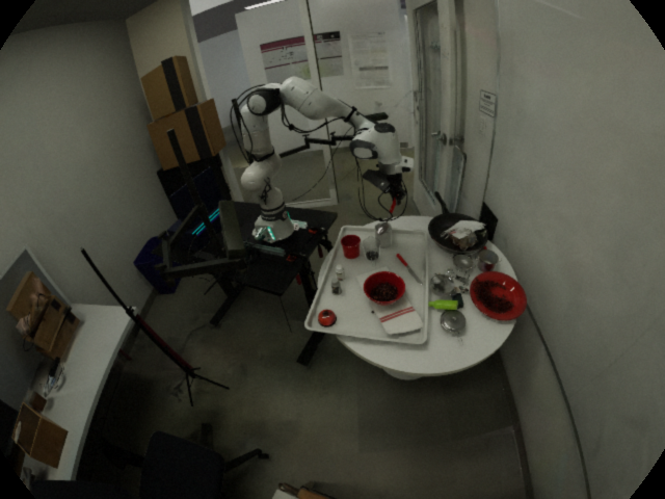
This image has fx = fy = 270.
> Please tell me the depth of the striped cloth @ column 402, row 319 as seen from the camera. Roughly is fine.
I'd say 93 cm.
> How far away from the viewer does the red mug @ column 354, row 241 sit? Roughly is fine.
Depth: 127 cm.
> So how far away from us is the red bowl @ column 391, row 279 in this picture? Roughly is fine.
I'd estimate 106 cm.
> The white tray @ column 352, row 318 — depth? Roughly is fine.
I'd estimate 99 cm.
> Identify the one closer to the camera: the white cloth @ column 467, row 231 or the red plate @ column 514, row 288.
The red plate is closer to the camera.
